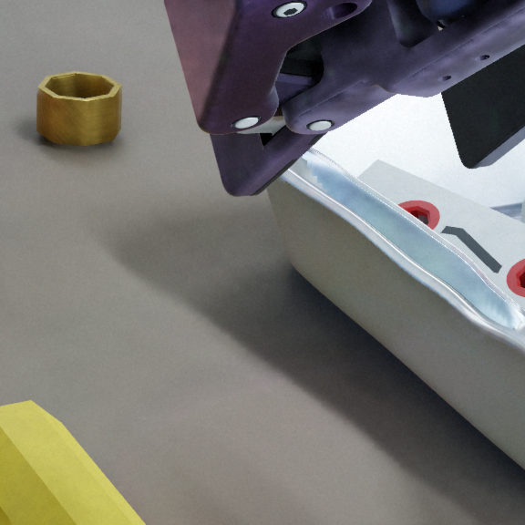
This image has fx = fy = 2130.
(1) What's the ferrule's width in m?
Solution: Best guess: 0.028 m.
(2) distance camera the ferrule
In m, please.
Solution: About 0.694 m.
